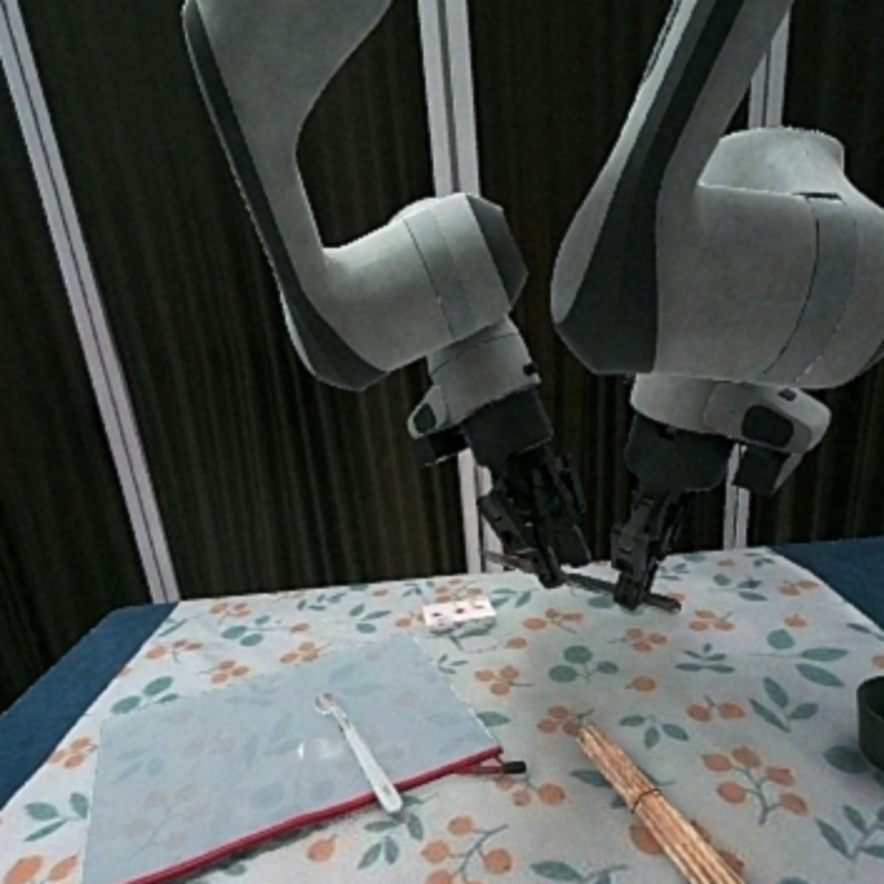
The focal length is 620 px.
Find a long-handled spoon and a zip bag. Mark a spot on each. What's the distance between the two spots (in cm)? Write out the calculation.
Long-handled spoon: at (371, 765), depth: about 52.5 cm
Zip bag: at (201, 777), depth: about 54.2 cm
Gap in the image plane: about 15.2 cm
Depth gap = 54.2 - 52.5 = 1.7 cm
Total distance = sqrt(gap in the image plane^2 + depth gap^2) = sqrt(15.2^2 + 1.7^2) = 15.3 cm
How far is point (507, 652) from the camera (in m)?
0.685
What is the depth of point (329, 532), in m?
1.076
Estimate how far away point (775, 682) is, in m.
0.590
